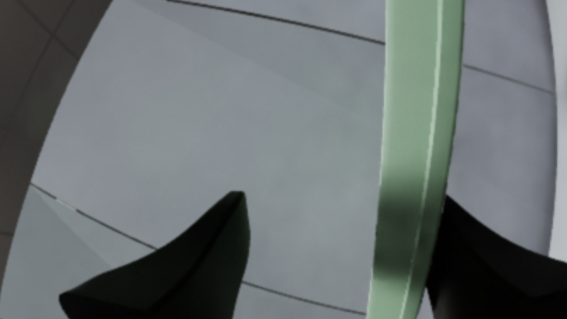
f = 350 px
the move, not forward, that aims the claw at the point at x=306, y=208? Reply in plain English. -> 2.4 cm left and 20.7 cm down to line up with the point at x=306, y=208.
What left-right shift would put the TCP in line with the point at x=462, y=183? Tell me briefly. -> Something like 20.0 cm right.
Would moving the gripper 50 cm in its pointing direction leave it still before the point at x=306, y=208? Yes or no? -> No.
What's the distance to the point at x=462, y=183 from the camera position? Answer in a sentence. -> It's 46.4 cm away.
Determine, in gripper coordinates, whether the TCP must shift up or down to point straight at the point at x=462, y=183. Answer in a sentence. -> For pointing at the point at x=462, y=183, the required vertical shift in the tool frame is down.
